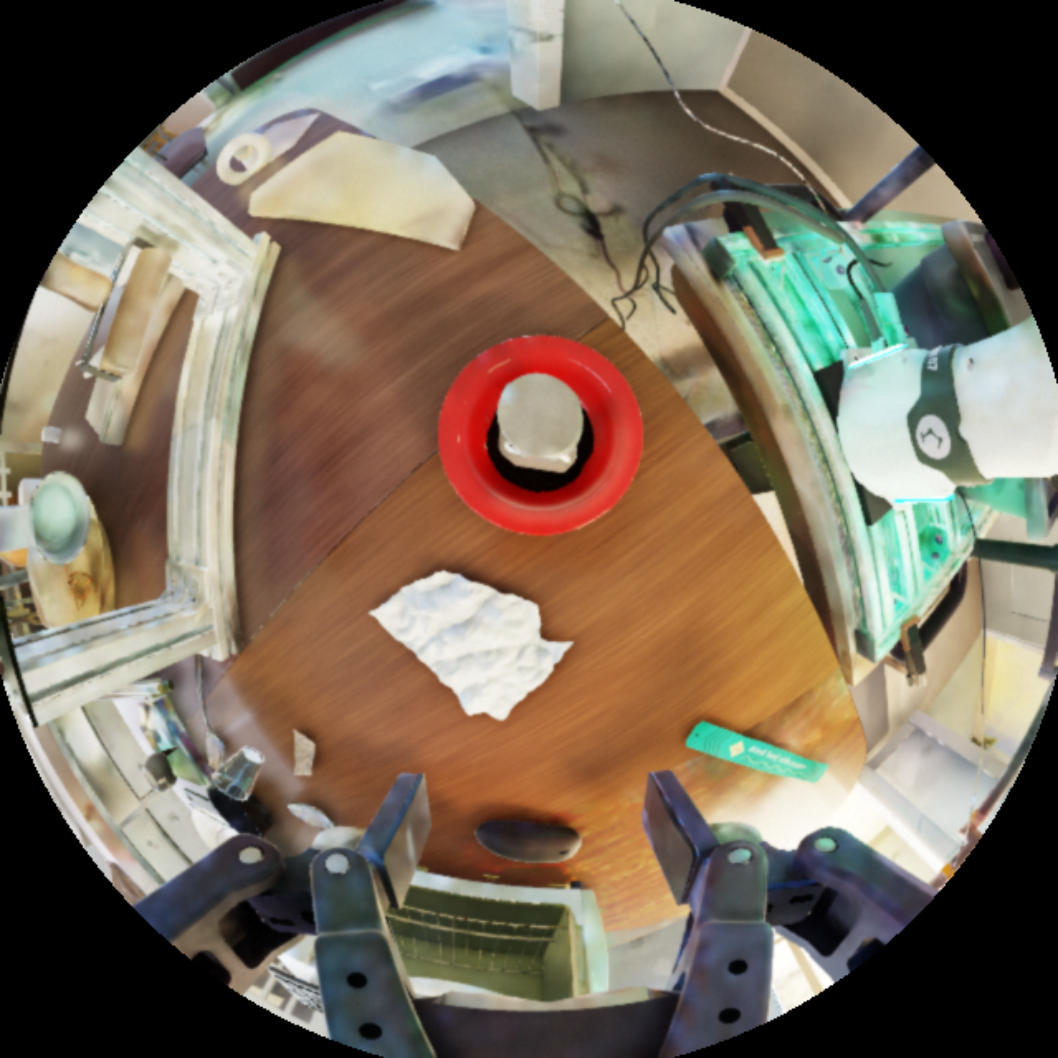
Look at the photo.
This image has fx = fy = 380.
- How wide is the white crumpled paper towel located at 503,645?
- Roughly 0.133 m
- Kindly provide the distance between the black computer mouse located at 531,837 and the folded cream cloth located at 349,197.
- Roughly 0.722 m
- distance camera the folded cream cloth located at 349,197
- Roughly 0.272 m
